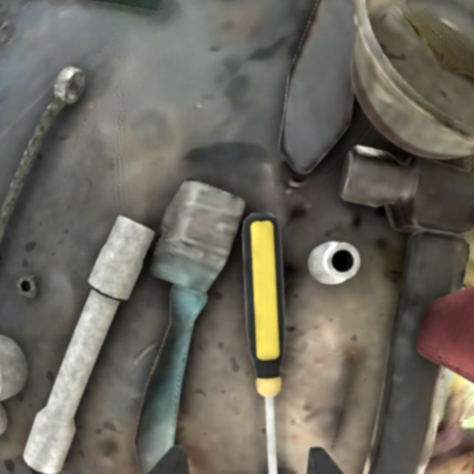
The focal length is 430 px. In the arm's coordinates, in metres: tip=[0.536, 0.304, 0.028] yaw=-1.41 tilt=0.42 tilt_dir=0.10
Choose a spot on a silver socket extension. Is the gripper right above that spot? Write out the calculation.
Silver socket extension: at (53, 442)
Going straight down, the gripper lands at: (246, 365)
Error right in the image ≈ -0.100 m
Error up in the image ≈ -0.044 m
Image right, in the arm's axes = (cos(yaw), sin(yaw)) = (cos(-1.41), sin(-1.41)) = (0.160, -0.987)
Image up, in the arm's axes = (-sin(yaw), cos(yaw)) = (0.987, 0.160)
Move = error right * image right + error up * image up = -0.100 * (0.160, -0.987) + (-0.044) * (0.987, 0.160) = (-0.059, 0.092) m
Target = tip + move = (0.536, 0.304) + (-0.059, 0.092) = (0.477, 0.396) m
Distance to move = sqrt((-0.059)^2 + 0.092^2) = 0.109 m
Lined up (within 0.02 m)? 0.109 >= 0.02, so no
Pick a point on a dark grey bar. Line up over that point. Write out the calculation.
Dark grey bar: at (399, 454)
Going straight down, the gripper lands at: (246, 365)
Error right in the image ≈ 0.078 m
Error up in the image ≈ -0.049 m
Image right, in the arm's axes = (cos(yaw), sin(yaw)) = (cos(-1.41), sin(-1.41)) = (0.160, -0.987)
Image up, in the arm's axes = (-sin(yaw), cos(yaw)) = (0.987, 0.160)
Move = error right * image right + error up * image up = 0.078 * (0.160, -0.987) + (-0.049) * (0.987, 0.160) = (-0.036, -0.085) m
Target = tip + move = (0.536, 0.304) + (-0.036, -0.085) = (0.500, 0.219) m
Distance to move = sqrt((-0.036)^2 + (-0.085)^2) = 0.092 m
Already lined up (within 0.02 m)? 0.092 >= 0.02, so no
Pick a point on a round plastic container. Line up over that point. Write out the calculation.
Round plastic container: at (445, 43)
Going straight down, the gripper lands at: (246, 365)
Error right in the image ≈ 0.102 m
Error up in the image ≈ 0.162 m
Image right, in the arm's axes = (cos(yaw), sin(yaw)) = (cos(-1.41), sin(-1.41)) = (0.160, -0.987)
Image up, in the arm's axes = (-sin(yaw), cos(yaw)) = (0.987, 0.160)
Move = error right * image right + error up * image up = 0.102 * (0.160, -0.987) + 0.162 * (0.987, 0.160) = (0.176, -0.075) m
Target = tip + move = (0.536, 0.304) + (0.176, -0.075) = (0.712, 0.229) m
Distance to move = sqrt(0.176^2 + (-0.075)^2) = 0.191 m
Already lined up (within 0.02 m)? 0.191 >= 0.02, so no
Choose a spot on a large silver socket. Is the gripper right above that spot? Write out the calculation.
Large silver socket: at (4, 368)
Going straight down, the gripper lands at: (246, 365)
Error right in the image ≈ -0.125 m
Error up in the image ≈ -0.006 m
Image right, in the arm's axes = (cos(yaw), sin(yaw)) = (cos(-1.41), sin(-1.41)) = (0.160, -0.987)
Image up, in the arm's axes = (-sin(yaw), cos(yaw)) = (0.987, 0.160)
Move = error right * image right + error up * image up = -0.125 * (0.160, -0.987) + (-0.006) * (0.987, 0.160) = (-0.026, 0.122) m
Target = tip + move = (0.536, 0.304) + (-0.026, 0.122) = (0.510, 0.426) m
Distance to move = sqrt((-0.026)^2 + 0.122^2) = 0.125 m
Lined up (within 0.02 m)? 0.125 >= 0.02, so no
